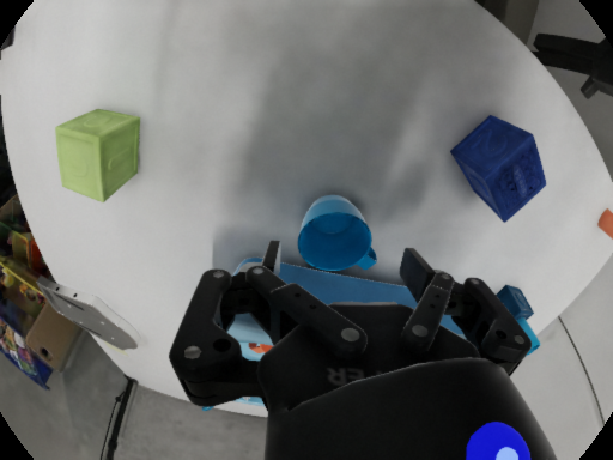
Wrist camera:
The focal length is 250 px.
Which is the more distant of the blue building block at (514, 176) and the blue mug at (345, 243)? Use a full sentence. Looking at the blue building block at (514, 176) and the blue mug at (345, 243), the one further back is the blue mug.
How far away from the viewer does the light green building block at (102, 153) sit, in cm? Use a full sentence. The depth of the light green building block at (102, 153) is 12.2 centimetres.
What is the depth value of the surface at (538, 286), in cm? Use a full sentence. From the lens, the surface at (538, 286) is about 29.4 centimetres away.
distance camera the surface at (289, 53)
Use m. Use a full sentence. The camera sees the surface at (289, 53) at a depth of 0.135 metres.
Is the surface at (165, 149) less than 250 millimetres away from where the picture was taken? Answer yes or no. yes
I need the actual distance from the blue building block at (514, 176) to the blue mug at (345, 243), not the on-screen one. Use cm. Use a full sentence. The segment joining the blue building block at (514, 176) and the blue mug at (345, 243) has a length of 14.9 centimetres.
